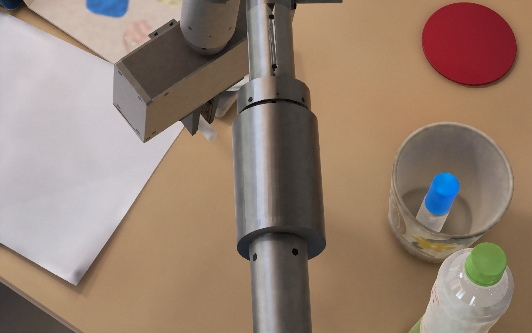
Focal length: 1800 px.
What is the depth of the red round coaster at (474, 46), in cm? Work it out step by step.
Actual size ≈ 9.3 cm
Edge pixels: (426, 22), (512, 65)
Size in pixels = √((512 - 426)² + (65 - 22)²) = 96 px
Distance from the camera = focal length × actual size / size in pixels = 1800 × 9.3 / 96 = 174.4 cm
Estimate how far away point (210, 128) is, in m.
1.570
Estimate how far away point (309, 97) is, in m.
1.237
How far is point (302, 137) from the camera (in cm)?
120.1
